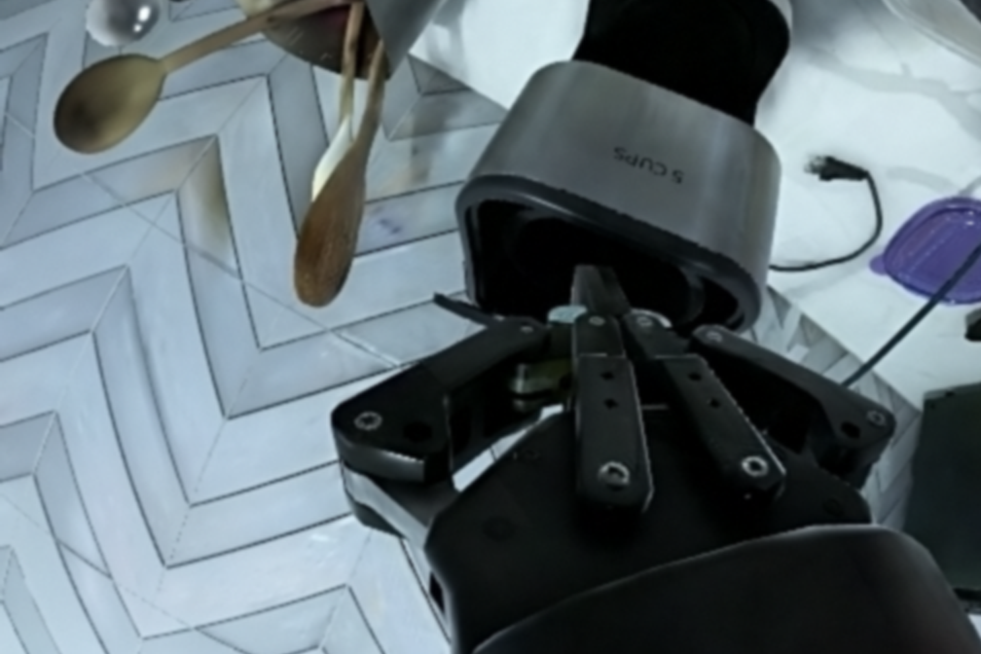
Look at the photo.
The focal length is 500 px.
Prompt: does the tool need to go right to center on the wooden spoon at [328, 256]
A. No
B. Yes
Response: A

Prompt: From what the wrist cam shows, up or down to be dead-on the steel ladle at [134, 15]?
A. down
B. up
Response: B

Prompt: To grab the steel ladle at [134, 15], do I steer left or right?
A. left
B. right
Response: A

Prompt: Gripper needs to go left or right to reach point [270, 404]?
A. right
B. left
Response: B

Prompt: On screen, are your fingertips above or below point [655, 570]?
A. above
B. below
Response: A

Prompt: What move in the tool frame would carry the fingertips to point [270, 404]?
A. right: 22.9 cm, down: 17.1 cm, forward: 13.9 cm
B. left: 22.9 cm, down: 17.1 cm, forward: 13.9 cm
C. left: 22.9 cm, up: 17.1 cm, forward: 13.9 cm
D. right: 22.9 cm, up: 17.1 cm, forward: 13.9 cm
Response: B

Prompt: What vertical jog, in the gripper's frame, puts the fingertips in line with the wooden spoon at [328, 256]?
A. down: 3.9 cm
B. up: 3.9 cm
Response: A

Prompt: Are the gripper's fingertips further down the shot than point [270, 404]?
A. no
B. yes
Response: A

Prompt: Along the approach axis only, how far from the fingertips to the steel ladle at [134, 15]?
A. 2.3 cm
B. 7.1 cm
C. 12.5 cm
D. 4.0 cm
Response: C

